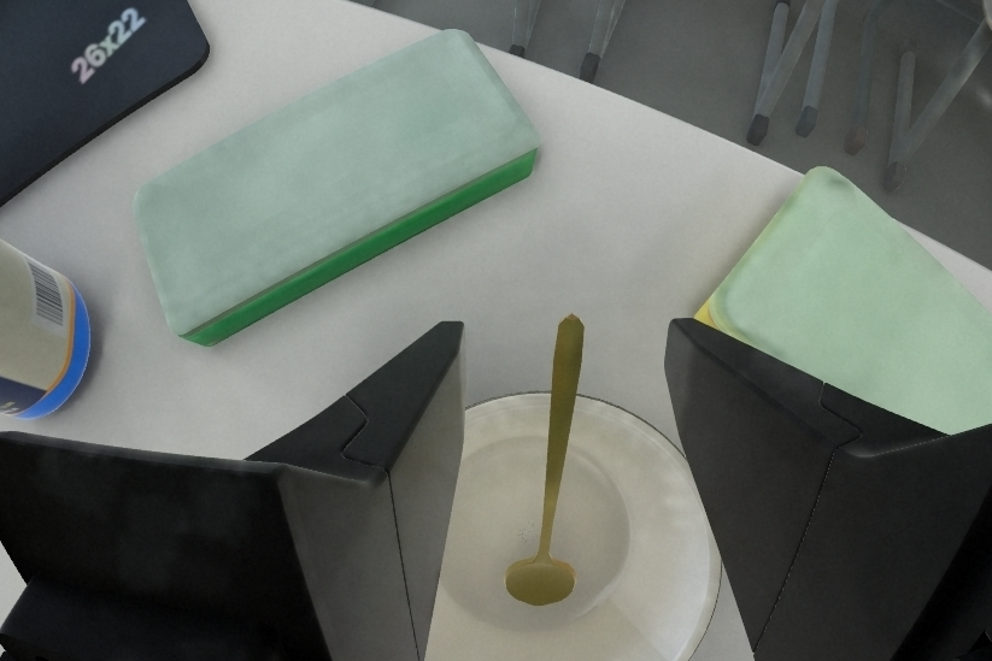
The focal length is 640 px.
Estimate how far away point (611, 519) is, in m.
0.213
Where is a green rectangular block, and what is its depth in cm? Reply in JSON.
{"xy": [200, 222], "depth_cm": 22.2}
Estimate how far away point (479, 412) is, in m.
0.133
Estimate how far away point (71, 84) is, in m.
0.285
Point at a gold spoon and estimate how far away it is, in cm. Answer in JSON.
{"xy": [530, 577], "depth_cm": 19.5}
